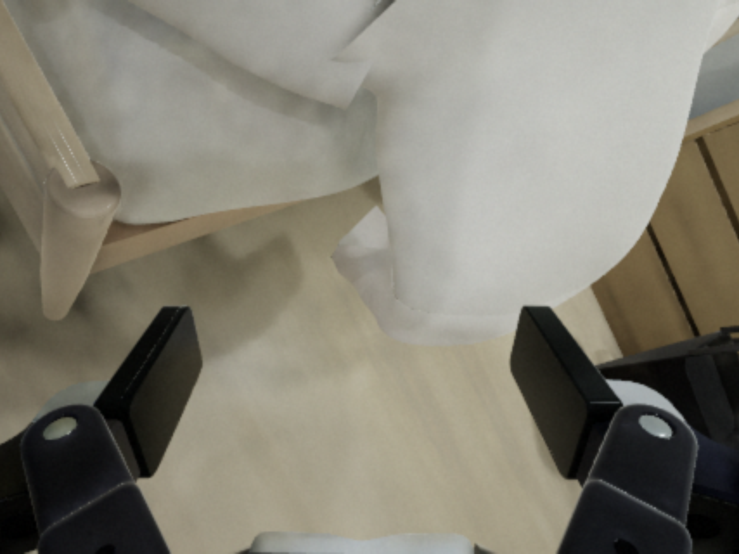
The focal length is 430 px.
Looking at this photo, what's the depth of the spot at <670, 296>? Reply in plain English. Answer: Seen from the camera, the spot at <670, 296> lies at a depth of 1726 mm.
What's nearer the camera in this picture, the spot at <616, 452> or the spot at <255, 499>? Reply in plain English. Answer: Depth-wise, of the spot at <616, 452> and the spot at <255, 499>, the nearer is the spot at <616, 452>.
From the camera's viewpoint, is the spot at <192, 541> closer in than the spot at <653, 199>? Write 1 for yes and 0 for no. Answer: 0
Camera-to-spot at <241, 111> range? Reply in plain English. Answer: The camera is separated from the spot at <241, 111> by 305 mm.
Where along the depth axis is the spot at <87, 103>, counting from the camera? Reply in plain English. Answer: The z-distance from the camera to the spot at <87, 103> is 326 mm.
